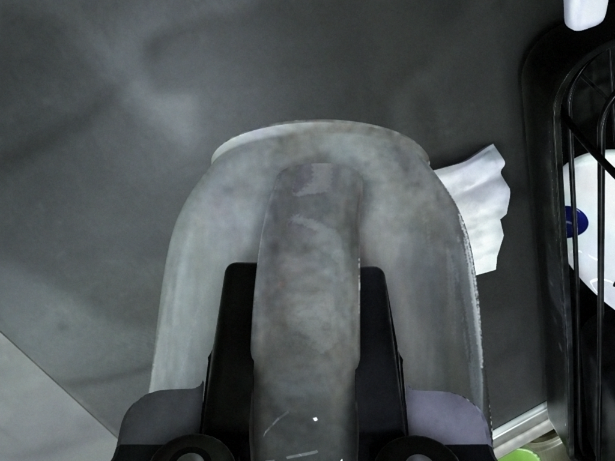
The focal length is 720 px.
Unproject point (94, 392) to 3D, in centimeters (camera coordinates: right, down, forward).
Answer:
(-13.0, 9.9, 44.2)

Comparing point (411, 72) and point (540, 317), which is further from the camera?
point (540, 317)

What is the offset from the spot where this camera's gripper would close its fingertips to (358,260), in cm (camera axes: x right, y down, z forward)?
(0.9, -0.9, -1.4)

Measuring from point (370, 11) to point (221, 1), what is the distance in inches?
2.98

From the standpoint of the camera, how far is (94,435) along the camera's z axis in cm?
169.1

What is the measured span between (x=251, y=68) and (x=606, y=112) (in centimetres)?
16.9

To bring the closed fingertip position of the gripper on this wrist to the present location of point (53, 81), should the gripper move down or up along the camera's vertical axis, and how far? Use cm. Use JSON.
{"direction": "up", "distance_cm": 8.2}

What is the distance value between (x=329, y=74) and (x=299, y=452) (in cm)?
28.3

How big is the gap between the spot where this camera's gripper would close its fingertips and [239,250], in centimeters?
2.4

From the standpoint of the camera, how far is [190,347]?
0.15 metres

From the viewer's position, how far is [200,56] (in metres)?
0.34

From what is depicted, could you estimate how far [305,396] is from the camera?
0.11 m

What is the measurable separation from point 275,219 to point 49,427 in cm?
166.8

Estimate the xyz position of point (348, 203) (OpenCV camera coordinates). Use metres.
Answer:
(0.008, -0.005, 0.142)

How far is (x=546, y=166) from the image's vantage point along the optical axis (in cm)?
40.7

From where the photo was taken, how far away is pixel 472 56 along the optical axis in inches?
15.37

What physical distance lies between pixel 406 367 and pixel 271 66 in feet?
0.79

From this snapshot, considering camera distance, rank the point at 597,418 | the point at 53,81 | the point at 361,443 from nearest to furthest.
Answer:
1. the point at 361,443
2. the point at 53,81
3. the point at 597,418

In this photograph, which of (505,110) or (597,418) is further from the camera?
(597,418)

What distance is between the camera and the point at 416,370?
0.483 feet

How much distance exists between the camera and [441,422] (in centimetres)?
10.7

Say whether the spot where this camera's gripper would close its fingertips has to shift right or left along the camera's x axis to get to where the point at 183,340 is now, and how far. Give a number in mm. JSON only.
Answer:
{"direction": "left", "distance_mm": 27}

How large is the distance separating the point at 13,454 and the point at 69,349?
1.41 meters

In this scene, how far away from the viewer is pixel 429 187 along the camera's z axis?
0.552 feet

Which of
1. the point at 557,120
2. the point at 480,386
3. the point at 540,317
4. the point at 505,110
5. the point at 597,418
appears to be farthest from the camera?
the point at 540,317

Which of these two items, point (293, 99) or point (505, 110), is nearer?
point (293, 99)

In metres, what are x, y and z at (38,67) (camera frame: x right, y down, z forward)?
(-0.120, -0.073, 0.322)
